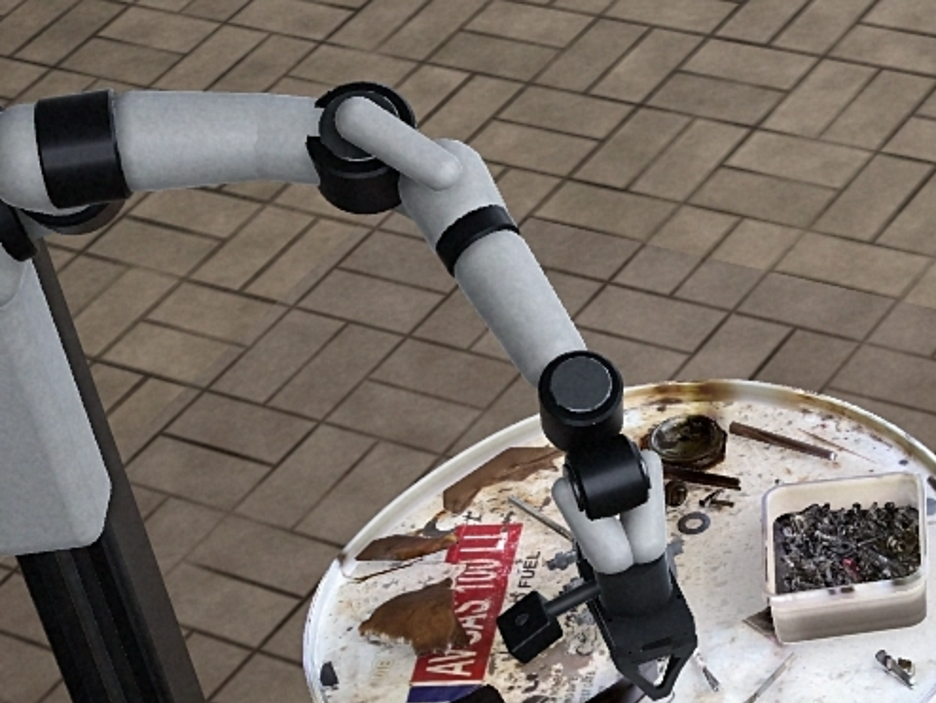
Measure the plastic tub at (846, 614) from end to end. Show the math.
Real size ≈ 13.8 cm
Edge pixels: (761, 566), (928, 548)
Size in the image = √((928 - 761)² + (566 - 548)²) = 168 px
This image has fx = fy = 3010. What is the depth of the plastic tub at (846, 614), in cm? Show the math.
Distance from the camera = focal length · real size / size in the image = 3010 · 13.8 / 168 = 247.2 cm
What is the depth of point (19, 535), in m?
2.69
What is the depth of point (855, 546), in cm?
255.5
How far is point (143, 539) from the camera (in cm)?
295.7
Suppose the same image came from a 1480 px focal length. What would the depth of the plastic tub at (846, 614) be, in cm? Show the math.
Distance from the camera = focal length · real size / size in the image = 1480 · 13.8 / 168 = 121.6 cm
